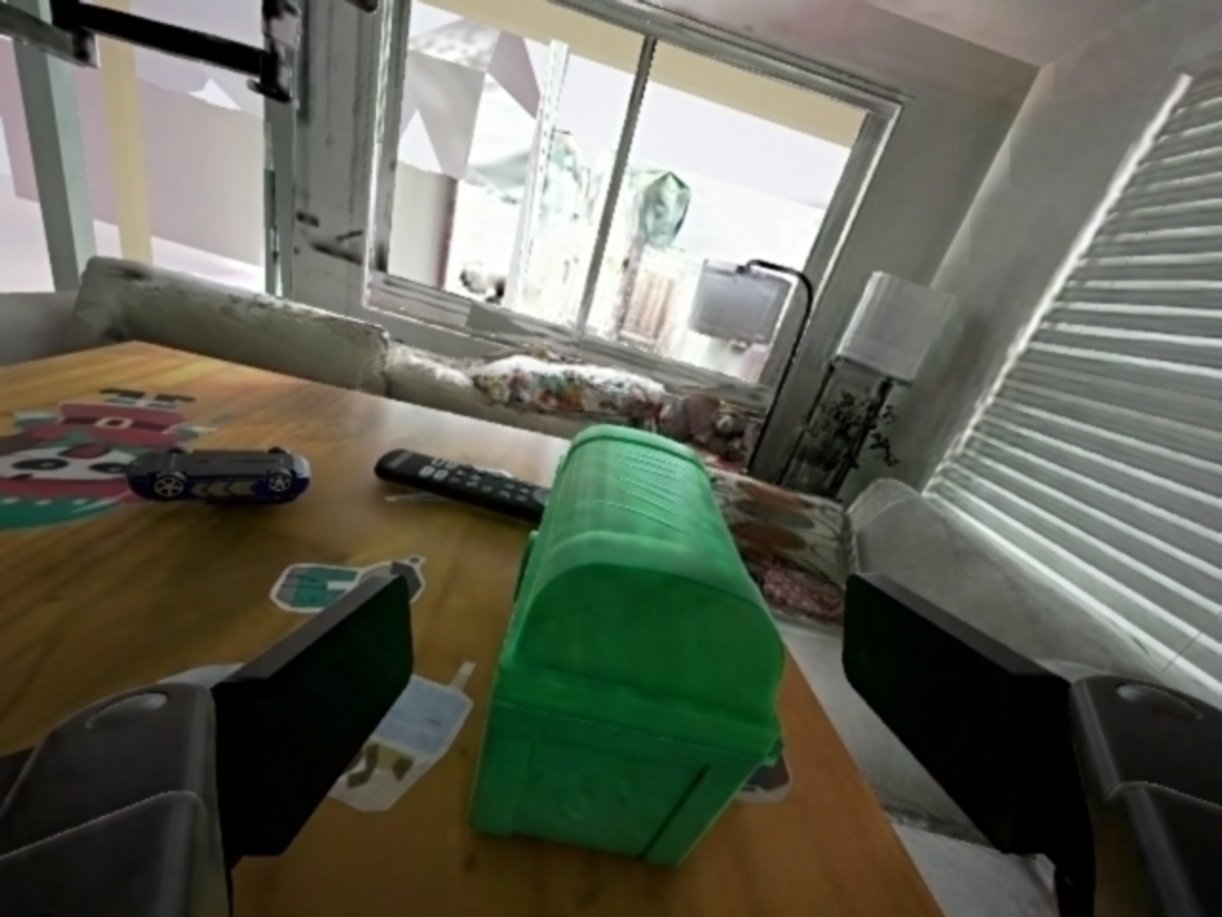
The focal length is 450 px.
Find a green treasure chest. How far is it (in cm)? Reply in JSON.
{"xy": [619, 572], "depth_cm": 11.4}
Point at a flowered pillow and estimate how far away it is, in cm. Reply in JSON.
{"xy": [596, 396], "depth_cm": 140.2}
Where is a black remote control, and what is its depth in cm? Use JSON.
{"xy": [499, 490], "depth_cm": 29.8}
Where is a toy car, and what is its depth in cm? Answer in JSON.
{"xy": [224, 484], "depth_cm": 22.1}
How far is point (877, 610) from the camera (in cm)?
7.7
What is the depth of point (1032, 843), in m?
0.05
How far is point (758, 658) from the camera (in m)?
0.12
